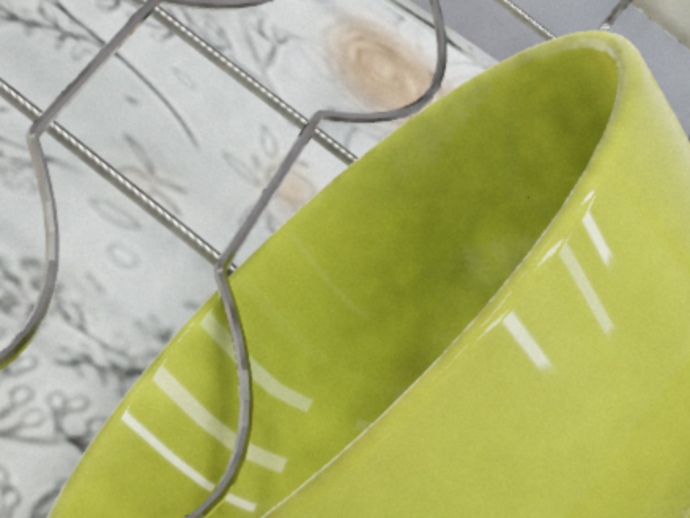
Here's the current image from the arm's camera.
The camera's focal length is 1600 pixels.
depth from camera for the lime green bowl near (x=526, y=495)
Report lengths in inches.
~7.0 inches
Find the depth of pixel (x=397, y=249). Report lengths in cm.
~27.7 centimeters
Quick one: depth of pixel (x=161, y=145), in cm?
~36.2 centimeters
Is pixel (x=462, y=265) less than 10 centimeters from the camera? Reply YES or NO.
NO
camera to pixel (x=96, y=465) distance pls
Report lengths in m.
~0.257 meters
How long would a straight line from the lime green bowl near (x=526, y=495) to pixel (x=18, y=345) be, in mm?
~95 millimeters
